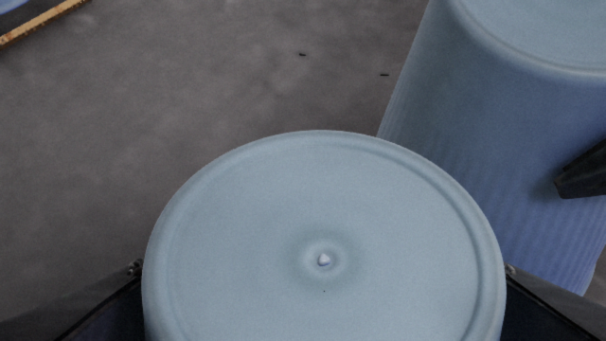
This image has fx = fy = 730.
From the tips of the fingers, how far forward along the approach axis is the spot at column 455, row 105, in meters? Answer in JSON. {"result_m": 0.04}
How far to go forward till I'm level with the spot at column 78, row 169, in meters? Answer in JSON. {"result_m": 0.14}
How far are the tips of the gripper jaws from the spot at column 347, row 70, in meters? Answer in JSON. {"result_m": 0.19}
